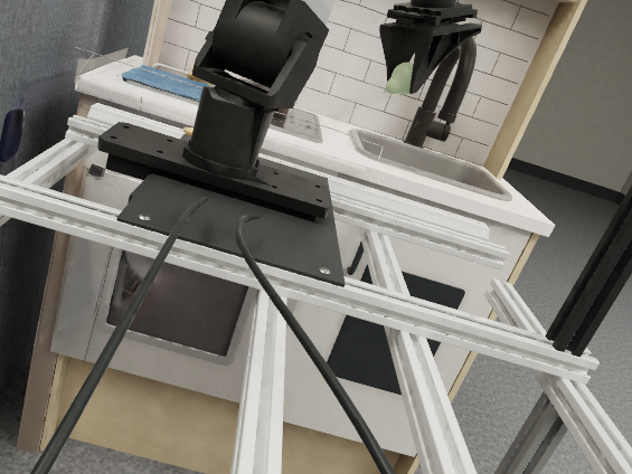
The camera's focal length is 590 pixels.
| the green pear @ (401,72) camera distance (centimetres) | 77.6 |
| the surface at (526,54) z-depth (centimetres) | 100.8 |
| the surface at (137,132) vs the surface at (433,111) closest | surface at (137,132) |
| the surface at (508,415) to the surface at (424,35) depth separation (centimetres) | 86.2 |
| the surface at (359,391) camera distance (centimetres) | 93.0 |
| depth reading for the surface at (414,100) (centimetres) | 102.9 |
